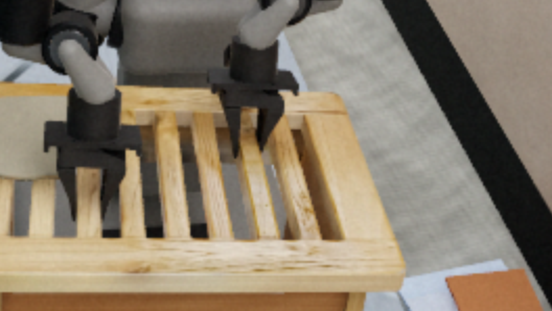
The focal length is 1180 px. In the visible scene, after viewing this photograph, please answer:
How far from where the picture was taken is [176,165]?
53.10 inches

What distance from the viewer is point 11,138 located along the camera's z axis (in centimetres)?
133.9

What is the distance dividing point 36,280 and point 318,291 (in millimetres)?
289

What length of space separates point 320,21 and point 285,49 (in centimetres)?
22.4

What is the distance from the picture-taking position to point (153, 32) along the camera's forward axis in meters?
1.596

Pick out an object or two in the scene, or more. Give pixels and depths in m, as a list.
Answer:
- wooden stool (270, 272): 1.206 m

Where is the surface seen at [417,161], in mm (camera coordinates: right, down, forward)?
(302, 13, 2538)

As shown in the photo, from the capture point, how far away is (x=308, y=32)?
2824mm

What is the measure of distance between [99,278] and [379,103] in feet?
5.124

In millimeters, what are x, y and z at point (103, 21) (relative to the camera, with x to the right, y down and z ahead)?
(-238, -184, 1611)

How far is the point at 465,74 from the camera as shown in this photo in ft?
8.169

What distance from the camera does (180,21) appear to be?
159.5 centimetres

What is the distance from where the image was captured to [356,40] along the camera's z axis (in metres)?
2.807

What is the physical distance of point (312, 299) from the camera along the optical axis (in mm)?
1274
